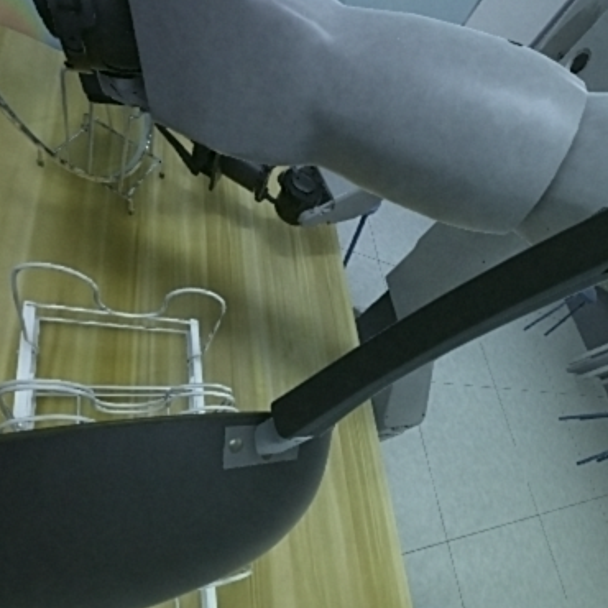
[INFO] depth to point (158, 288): 56 centimeters
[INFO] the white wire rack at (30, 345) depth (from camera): 41 centimeters
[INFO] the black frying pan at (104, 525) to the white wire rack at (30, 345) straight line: 34 centimeters
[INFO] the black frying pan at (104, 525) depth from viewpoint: 13 centimeters
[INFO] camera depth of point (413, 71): 23 centimeters
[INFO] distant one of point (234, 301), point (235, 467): Point (234, 301)
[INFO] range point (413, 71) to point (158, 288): 45 centimeters
